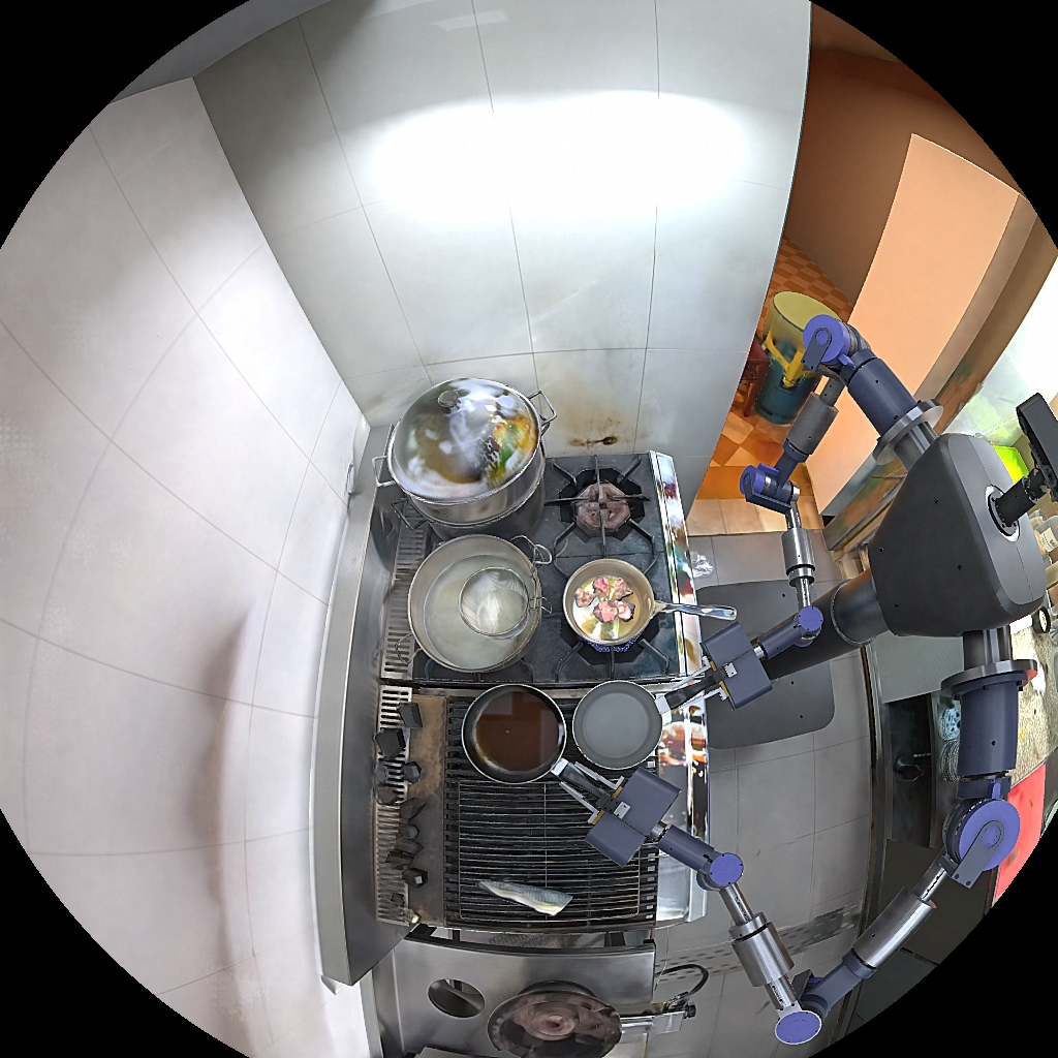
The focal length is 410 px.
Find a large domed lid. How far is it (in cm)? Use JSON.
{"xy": [435, 446], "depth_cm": 73.7}
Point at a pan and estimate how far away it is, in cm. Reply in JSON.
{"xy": [600, 632], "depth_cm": 88.2}
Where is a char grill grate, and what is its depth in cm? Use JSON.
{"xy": [498, 928], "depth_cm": 58.5}
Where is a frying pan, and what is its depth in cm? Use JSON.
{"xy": [619, 722], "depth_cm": 76.8}
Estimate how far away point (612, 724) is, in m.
0.77
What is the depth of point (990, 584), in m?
0.28
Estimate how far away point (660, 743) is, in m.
0.81
